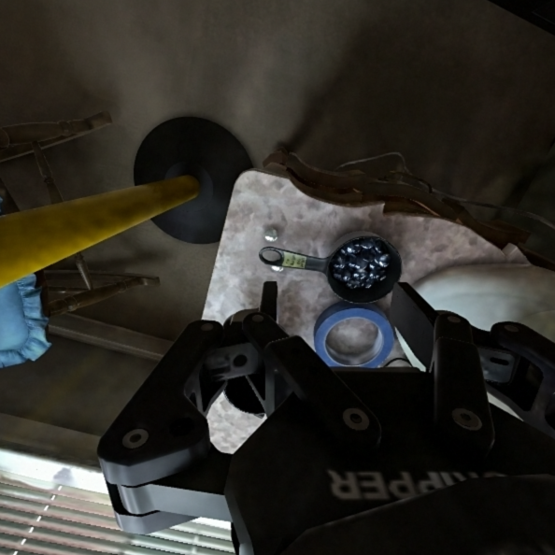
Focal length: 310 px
the dark measuring cup near x=358, y=295 depth estimate (centimeters):
39.2
measured distance the yellow barricade post near x=192, y=207 to pixel x=525, y=352 (centimeters):
85.8
nearer item, pixel x=501, y=260 vs the yellow barricade post near x=192, y=207:
pixel x=501, y=260
nearer item, pixel x=143, y=86 vs pixel x=525, y=352:
pixel x=525, y=352
pixel x=405, y=277 distance from viewpoint (centimeters):
40.3
range pixel x=143, y=86 to the dark measuring cup near x=358, y=295 (centimeters):
81.6
